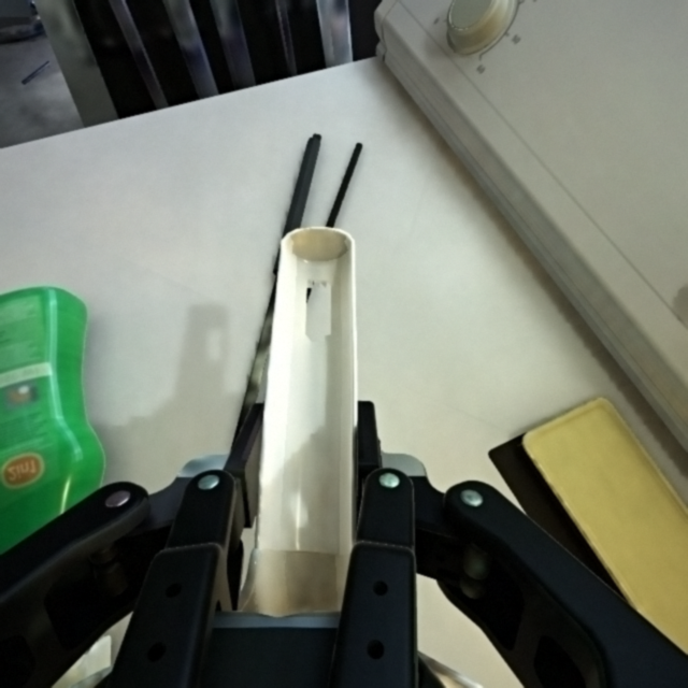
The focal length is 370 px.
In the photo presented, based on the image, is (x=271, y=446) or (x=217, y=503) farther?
(x=271, y=446)

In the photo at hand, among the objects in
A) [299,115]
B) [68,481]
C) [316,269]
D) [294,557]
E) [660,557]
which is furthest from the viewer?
[299,115]

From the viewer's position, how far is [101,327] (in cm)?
30.8

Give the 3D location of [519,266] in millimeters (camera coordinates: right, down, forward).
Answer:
(164, -73, 343)

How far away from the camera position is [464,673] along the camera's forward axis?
223 millimetres

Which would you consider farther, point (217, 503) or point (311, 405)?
point (311, 405)

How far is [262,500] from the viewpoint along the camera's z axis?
0.111m

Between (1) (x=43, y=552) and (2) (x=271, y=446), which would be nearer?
(1) (x=43, y=552)

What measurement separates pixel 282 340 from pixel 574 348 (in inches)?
11.03

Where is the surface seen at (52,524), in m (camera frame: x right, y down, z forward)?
(-0.061, 0.038, 0.077)

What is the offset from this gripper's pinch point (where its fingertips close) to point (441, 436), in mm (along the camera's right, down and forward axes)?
(85, 40, 143)

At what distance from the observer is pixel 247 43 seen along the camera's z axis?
2.257 feet

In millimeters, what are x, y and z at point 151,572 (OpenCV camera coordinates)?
(-33, 39, 63)

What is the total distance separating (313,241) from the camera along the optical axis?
0.145m

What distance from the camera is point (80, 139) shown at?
1.294 ft

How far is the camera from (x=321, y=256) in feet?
0.485

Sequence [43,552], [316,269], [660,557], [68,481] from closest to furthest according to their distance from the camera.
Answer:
[43,552] → [316,269] → [68,481] → [660,557]

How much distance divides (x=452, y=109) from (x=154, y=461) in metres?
0.415

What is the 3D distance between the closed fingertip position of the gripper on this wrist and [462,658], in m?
0.204

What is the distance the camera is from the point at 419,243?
0.350 metres

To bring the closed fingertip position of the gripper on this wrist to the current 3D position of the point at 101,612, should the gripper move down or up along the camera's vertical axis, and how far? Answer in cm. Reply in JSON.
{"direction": "down", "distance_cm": 3.0}

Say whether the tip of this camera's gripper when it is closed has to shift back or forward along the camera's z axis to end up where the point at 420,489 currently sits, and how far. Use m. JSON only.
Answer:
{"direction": "back", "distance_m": 0.043}

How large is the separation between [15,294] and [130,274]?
8.9 centimetres

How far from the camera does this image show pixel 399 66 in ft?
1.435

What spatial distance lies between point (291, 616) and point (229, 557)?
3.9 cm

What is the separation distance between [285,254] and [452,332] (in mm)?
210

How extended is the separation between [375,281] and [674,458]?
268 millimetres
